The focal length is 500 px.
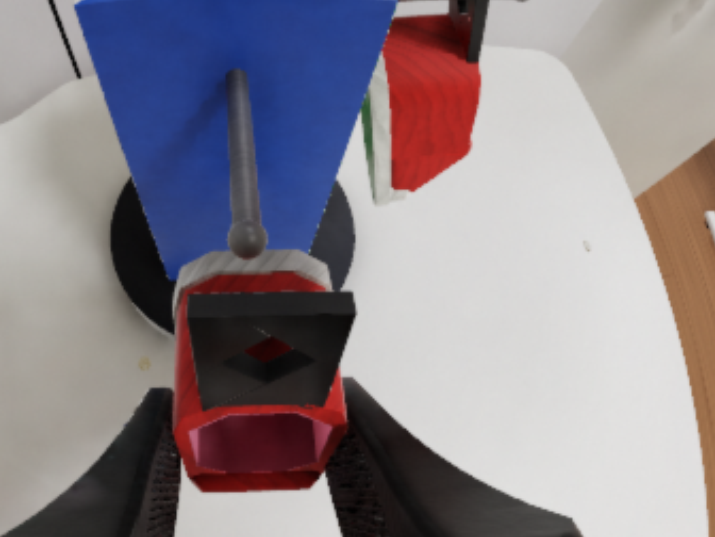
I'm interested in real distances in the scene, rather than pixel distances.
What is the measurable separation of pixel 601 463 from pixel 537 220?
161mm

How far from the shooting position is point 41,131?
269 mm

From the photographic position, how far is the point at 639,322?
324mm

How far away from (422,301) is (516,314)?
0.206 feet

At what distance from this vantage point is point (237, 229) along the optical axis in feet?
0.255

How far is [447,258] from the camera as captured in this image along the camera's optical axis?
0.980 ft

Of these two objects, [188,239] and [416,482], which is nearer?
[416,482]

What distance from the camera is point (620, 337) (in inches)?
12.38

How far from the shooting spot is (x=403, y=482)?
7.2cm

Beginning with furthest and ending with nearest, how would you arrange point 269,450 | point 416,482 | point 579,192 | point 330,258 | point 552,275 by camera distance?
1. point 579,192
2. point 552,275
3. point 330,258
4. point 269,450
5. point 416,482

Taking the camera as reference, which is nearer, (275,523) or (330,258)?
(275,523)

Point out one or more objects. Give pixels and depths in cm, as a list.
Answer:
- multicoloured prism (288,37): 10.0 cm
- shoe (286,305): 6.3 cm

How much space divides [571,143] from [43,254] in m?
0.376

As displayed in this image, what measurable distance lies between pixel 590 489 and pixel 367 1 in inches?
11.65

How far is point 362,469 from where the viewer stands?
0.286 feet

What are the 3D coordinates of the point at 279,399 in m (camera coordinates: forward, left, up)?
(0.081, 0.013, -0.022)

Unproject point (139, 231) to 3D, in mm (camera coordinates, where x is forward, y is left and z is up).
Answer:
(241, 111, 22)

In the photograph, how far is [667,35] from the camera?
39.9 cm
